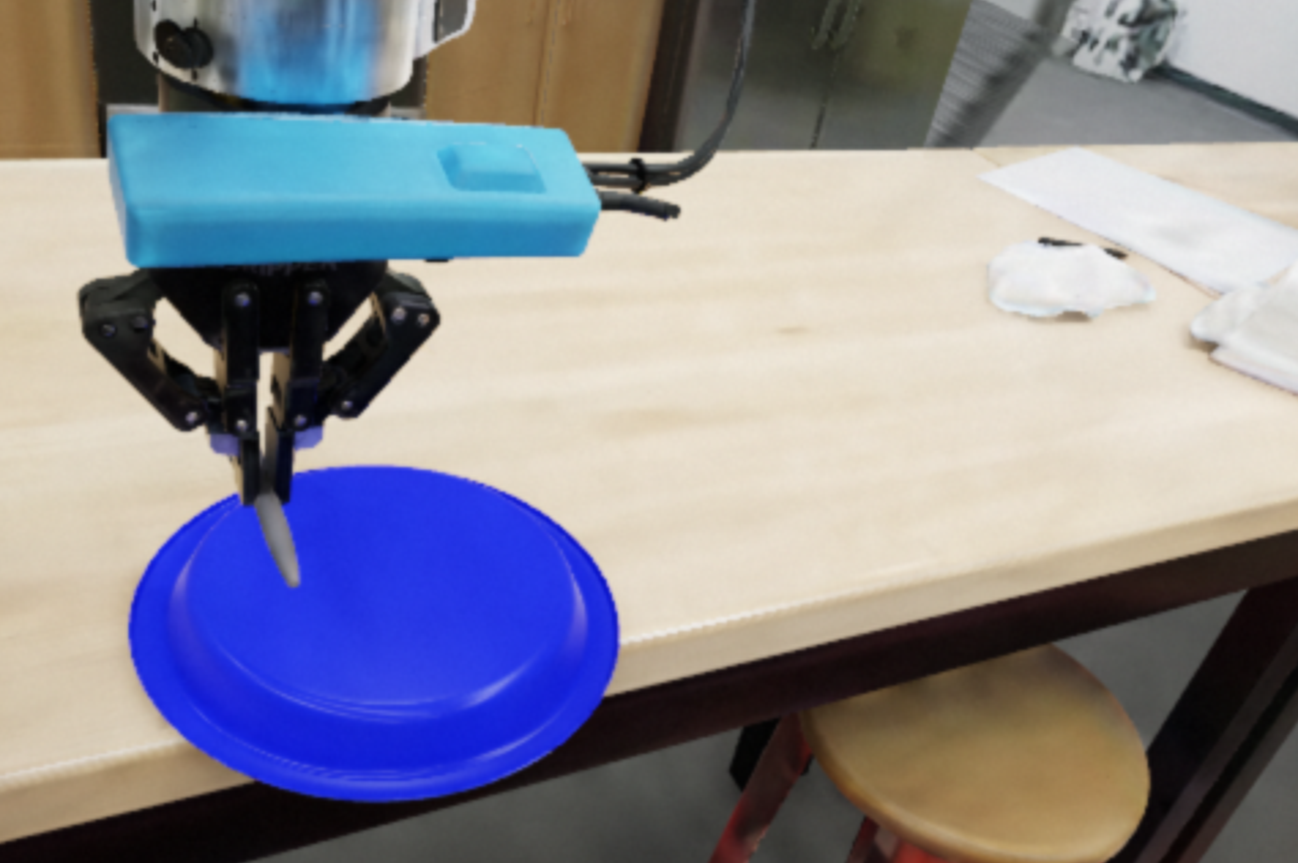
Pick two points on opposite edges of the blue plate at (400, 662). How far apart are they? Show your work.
True size ≈ 22.1 cm
Opposite edges: (128, 633), (619, 633)
Apparent size = 619 − 128 = 491 px
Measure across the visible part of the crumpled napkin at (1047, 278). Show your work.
True size ≈ 14.1 cm
Opposite edges: (986, 276), (1150, 284)
Apparent size = √((1150 − 986)² + (284 − 276)²) = 164 px
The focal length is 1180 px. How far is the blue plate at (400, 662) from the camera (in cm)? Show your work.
Distance from the camera = focal length × true size ÷ apparent size = 1180 × 22.1 ÷ 491 = 53.1 cm
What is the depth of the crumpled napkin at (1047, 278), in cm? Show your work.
Distance from the camera = focal length × true size ÷ apparent size = 1180 × 14.1 ÷ 164 = 101.5 cm
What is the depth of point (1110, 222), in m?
1.166
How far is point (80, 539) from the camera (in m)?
0.561
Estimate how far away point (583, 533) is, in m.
0.629
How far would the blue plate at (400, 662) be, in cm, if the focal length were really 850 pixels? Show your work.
Distance from the camera = focal length × true size ÷ apparent size = 850 × 22.1 ÷ 491 = 38.3 cm
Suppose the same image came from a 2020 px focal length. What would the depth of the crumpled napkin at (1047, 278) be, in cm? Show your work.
Distance from the camera = focal length × true size ÷ apparent size = 2020 × 14.1 ÷ 164 = 173.7 cm
